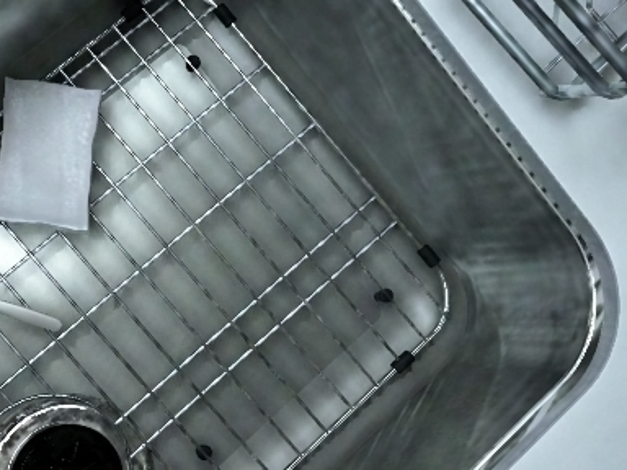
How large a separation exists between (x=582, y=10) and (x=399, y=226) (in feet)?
1.191

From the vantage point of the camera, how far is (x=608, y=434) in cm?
62.3

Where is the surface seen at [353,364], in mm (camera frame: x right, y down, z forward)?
(32, 105, 847)

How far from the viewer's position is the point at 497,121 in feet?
2.115

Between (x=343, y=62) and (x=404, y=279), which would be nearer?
(x=343, y=62)

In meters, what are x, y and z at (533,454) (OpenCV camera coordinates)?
(0.128, 0.128, 0.611)

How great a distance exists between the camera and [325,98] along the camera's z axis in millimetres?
822

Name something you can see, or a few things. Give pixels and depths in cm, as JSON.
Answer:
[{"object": "white rectangular block", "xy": [67, 116], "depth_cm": 76.6}, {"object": "silver dish rack", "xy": [583, 67], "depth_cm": 55.0}, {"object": "metal sink grid", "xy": [405, 359], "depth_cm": 82.6}, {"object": "fork", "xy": [18, 312], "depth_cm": 75.9}]

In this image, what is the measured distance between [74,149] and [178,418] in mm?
222

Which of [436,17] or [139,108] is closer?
[436,17]

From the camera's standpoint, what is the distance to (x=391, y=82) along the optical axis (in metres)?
0.717

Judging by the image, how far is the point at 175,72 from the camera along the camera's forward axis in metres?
0.834

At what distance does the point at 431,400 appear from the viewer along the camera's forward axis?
2.550 ft

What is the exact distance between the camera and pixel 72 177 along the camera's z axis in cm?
76.3

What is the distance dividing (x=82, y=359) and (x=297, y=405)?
0.173 metres

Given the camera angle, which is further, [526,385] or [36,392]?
[36,392]

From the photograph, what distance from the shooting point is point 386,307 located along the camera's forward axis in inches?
33.78

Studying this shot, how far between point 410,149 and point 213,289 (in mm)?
196
